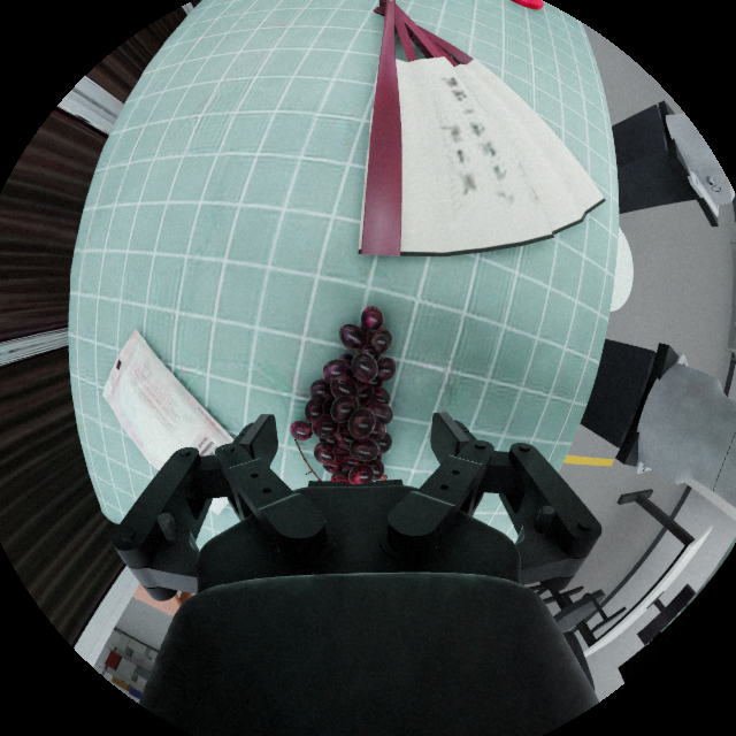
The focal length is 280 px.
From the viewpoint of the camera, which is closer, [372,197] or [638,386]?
[372,197]

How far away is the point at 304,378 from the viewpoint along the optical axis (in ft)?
0.705

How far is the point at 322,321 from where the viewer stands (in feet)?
0.674

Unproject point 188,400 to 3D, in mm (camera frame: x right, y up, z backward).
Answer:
(-154, -28, -204)

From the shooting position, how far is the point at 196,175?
168 millimetres

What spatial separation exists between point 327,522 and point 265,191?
222 mm

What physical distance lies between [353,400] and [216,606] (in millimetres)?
162

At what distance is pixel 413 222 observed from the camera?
182 mm

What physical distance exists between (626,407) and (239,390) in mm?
461

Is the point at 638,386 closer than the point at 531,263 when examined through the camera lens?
No

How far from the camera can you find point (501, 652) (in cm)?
1.5

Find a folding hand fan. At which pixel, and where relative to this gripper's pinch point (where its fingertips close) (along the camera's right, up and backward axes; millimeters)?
[461,129], offset (80, 215, 2)

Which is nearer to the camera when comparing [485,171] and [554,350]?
[485,171]

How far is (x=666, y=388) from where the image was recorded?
20.9 cm

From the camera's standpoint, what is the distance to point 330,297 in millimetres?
202

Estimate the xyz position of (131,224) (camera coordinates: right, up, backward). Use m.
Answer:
(-0.221, 0.134, -0.172)

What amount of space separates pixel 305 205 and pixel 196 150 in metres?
0.128

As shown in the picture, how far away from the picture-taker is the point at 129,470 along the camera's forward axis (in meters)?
0.229
